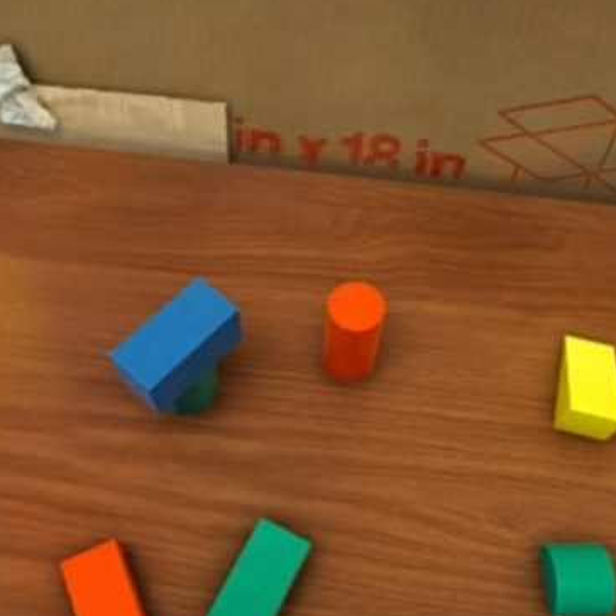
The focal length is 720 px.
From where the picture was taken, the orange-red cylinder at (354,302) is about 14.3 in away.
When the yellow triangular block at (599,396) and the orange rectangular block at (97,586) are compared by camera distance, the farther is the yellow triangular block.
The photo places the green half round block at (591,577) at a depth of 13.2 in.
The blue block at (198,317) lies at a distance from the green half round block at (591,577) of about 8.9 in.
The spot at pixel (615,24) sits 16.4 in from the camera.
